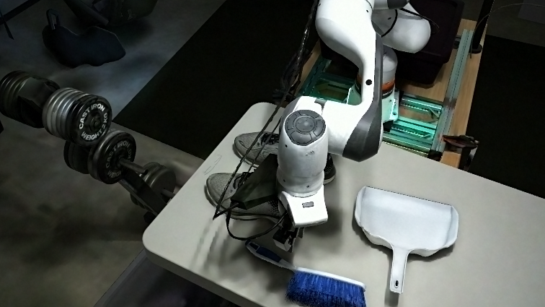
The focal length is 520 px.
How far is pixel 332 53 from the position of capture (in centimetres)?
189.7

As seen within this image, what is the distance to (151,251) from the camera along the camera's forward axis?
4.091 feet

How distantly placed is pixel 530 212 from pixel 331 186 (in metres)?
0.50

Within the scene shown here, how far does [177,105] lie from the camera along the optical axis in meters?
2.93

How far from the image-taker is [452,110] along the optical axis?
1.74 m

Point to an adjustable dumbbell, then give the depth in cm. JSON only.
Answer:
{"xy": [112, 157], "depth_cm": 150.2}

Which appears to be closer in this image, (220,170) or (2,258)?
(220,170)

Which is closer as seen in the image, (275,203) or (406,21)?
(275,203)

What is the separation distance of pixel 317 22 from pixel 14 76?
81.1cm

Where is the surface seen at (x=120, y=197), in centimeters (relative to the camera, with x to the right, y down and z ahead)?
(-72.1, 20.8, 248.1)

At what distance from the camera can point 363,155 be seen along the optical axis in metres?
0.94

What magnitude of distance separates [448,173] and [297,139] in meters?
0.71

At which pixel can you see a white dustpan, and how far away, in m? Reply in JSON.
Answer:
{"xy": [419, 223], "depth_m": 1.297}

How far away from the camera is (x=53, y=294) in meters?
2.13

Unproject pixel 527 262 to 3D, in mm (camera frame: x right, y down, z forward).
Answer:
(594, 254, 1222)

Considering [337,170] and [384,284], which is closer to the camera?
[384,284]

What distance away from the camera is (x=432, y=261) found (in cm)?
122.4

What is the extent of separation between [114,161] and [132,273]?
564 mm

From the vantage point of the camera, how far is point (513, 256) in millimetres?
1235
